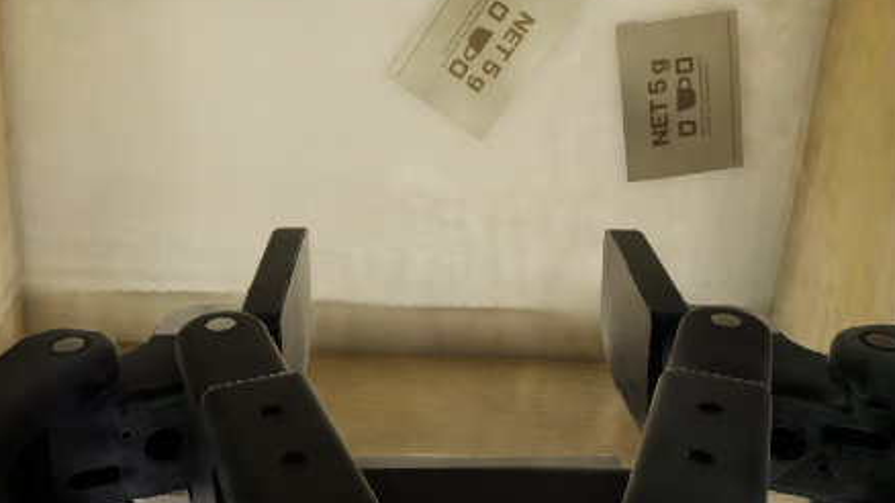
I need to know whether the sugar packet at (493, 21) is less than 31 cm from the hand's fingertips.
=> yes
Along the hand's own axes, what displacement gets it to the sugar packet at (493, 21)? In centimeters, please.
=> 2.1 cm to the right, then 2.7 cm up, then 17.0 cm forward
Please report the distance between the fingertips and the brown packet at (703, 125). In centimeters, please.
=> roughly 20.0 cm
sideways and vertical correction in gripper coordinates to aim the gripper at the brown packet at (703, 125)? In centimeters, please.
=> 10.3 cm to the right, then 1.4 cm down
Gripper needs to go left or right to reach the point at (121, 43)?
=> left
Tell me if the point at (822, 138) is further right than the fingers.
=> yes
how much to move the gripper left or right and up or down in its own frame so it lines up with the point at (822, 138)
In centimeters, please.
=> 14.5 cm to the right, then 1.6 cm down
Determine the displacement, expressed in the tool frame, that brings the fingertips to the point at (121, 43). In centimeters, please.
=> 11.8 cm to the left, then 1.8 cm up, then 17.1 cm forward
